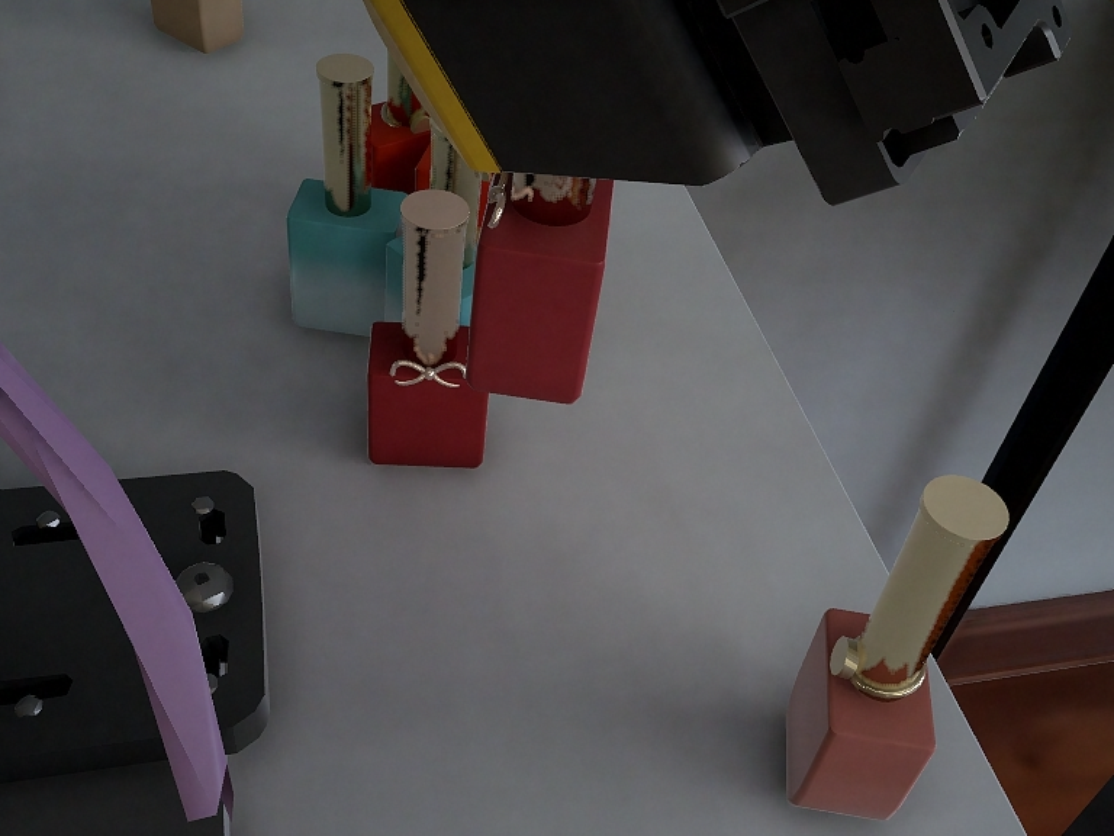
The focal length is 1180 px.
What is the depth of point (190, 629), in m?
0.148
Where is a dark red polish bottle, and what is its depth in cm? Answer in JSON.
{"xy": [535, 286], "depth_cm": 19.6}
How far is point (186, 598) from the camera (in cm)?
24.7
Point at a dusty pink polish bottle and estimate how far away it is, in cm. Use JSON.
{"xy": [853, 753], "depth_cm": 22.9}
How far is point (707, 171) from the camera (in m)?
0.143
